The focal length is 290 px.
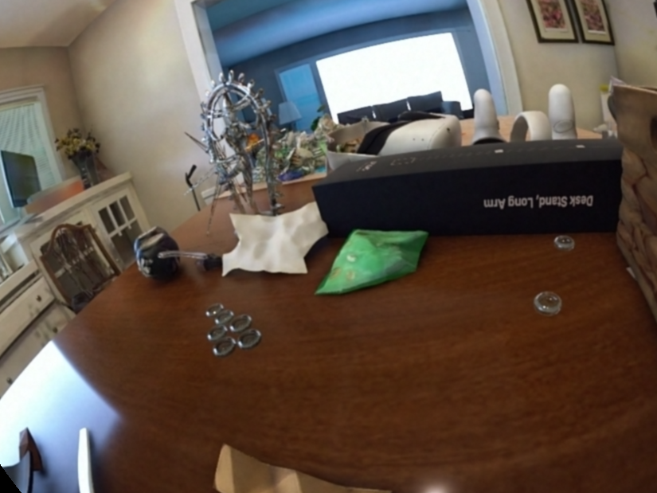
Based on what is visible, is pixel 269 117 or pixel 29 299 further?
pixel 29 299

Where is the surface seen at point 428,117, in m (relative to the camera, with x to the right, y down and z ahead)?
(0.143, -0.186, 0.365)

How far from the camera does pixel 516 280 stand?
16.9 centimetres

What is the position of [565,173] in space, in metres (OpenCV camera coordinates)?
(0.186, -0.055, 0.165)

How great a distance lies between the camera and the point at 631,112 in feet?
0.297

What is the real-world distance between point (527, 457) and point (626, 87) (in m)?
0.219

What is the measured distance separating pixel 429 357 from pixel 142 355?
238 millimetres

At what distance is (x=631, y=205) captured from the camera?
0.377 ft

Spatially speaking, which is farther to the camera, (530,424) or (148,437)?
(148,437)

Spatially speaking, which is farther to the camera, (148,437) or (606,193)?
(606,193)

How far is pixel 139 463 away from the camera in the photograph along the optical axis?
112mm

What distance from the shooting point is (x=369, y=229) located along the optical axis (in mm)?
289

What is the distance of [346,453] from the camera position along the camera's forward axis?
0.108m

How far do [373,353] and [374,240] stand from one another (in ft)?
0.361

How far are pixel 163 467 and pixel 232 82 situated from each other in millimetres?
370

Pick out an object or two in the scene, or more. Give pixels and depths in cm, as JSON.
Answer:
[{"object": "tan zigzag strip", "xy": [294, 490], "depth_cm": 8.0}, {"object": "white crumpled paper", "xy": [284, 249], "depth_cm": 28.7}, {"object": "white vr controller", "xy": [491, 123], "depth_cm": 33.9}, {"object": "metal ornament", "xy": [236, 137], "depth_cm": 32.7}]

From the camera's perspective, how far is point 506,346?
0.424 ft

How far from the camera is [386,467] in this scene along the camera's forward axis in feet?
0.317
